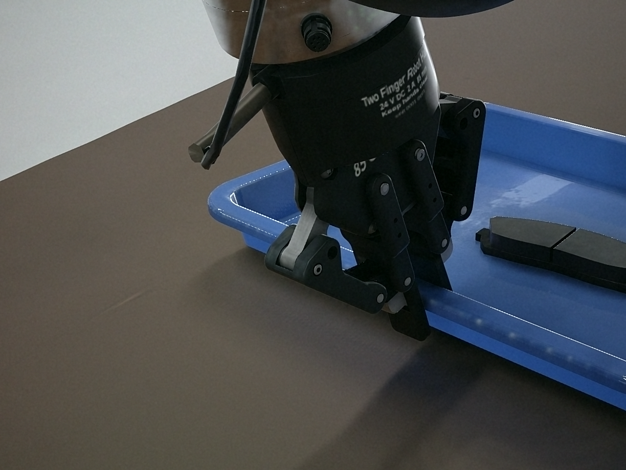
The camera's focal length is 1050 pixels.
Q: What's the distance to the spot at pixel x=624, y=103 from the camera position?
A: approximately 84.1 cm
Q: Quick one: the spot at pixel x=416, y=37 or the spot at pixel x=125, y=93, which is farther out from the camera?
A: the spot at pixel x=125, y=93
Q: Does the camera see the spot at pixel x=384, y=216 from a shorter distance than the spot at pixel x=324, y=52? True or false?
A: false
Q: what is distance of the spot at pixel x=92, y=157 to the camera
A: approximately 82.7 cm
